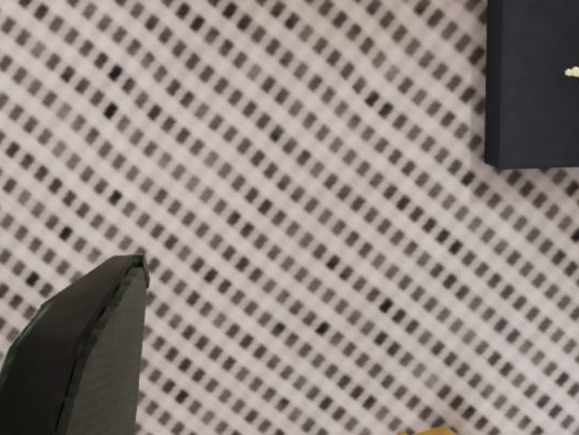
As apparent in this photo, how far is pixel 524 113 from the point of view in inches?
5.78

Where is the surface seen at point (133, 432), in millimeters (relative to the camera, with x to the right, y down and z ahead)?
(-21, 28, 98)

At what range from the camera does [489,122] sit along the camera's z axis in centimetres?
15.5

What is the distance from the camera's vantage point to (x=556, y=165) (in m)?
0.148

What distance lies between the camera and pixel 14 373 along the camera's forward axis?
0.076 metres

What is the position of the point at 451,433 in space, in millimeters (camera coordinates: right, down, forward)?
(37, 49, 168)

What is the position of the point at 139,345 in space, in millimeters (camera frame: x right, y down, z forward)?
(-21, 18, 103)

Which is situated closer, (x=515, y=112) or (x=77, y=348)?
(x=77, y=348)

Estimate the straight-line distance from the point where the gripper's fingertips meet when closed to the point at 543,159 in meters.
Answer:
0.056

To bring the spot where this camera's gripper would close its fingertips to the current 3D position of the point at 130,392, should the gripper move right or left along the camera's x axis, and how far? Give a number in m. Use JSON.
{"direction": "left", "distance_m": 0.035}

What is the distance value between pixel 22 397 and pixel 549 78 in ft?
0.378

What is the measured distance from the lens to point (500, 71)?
14.6 cm

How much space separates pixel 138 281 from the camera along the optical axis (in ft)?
0.339

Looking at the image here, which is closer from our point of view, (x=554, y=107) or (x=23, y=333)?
(x=23, y=333)

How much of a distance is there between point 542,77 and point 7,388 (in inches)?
4.52

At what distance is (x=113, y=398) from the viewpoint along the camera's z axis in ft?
0.291

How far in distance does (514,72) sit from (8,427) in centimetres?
11.4

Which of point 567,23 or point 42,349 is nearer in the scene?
point 42,349

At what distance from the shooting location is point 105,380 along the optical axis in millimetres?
85

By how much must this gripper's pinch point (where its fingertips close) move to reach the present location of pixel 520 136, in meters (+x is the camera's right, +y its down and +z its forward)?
(0.032, -0.024, 0.038)

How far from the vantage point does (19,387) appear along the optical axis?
0.243 feet

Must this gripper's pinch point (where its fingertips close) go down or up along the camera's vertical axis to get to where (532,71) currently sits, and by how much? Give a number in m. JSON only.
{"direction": "up", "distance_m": 0.036}

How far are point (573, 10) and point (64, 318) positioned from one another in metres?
0.112

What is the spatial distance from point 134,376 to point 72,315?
0.057 feet
